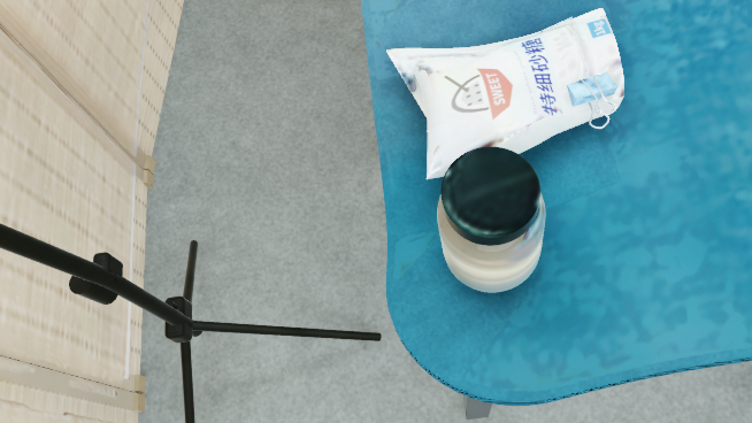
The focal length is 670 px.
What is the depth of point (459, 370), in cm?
47.9
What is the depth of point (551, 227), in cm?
51.2
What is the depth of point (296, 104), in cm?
145.0
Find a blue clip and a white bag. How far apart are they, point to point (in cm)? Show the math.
Blue clip: at (577, 87), depth ~ 50.2 cm
White bag: at (500, 89), depth ~ 49.8 cm
Difference in the image plane ~ 5.8 cm
Depth difference = 50.2 - 49.8 = 0.4 cm
Distance = sqrt(difference in the image plane**2 + depth difference**2) = sqrt(5.8**2 + 0.4**2) = 5.8 cm
